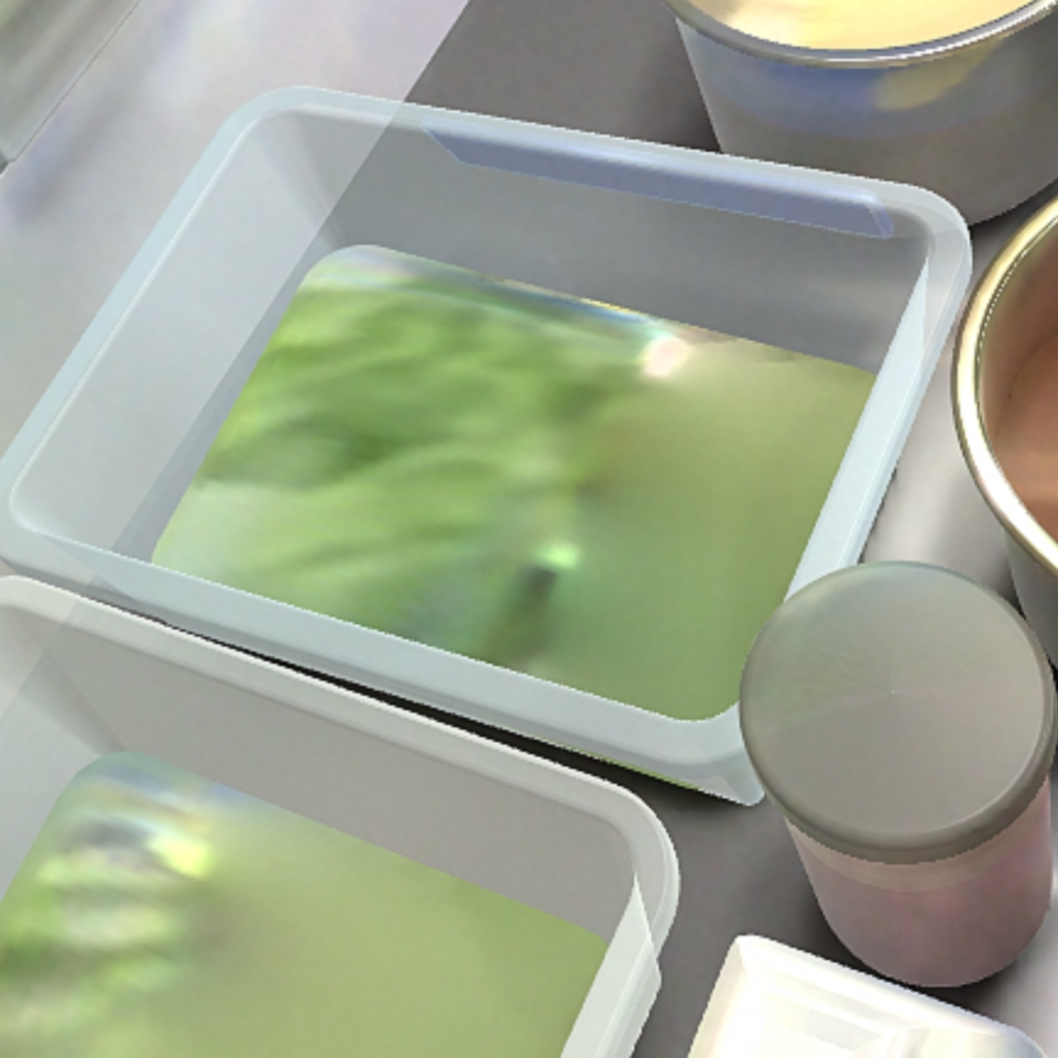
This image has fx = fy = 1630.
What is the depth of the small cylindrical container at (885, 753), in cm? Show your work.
True size ~ 5.8 cm
Edge pixels: (754, 773), (1047, 773)
Size in pixels = 1047 - 754 = 293 px
Depth = focal length * true size / size in pixels = 1630 * 5.8 / 293 = 32.3 cm
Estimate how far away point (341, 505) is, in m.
0.481
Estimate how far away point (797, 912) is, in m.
0.424
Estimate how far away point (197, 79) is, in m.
0.793
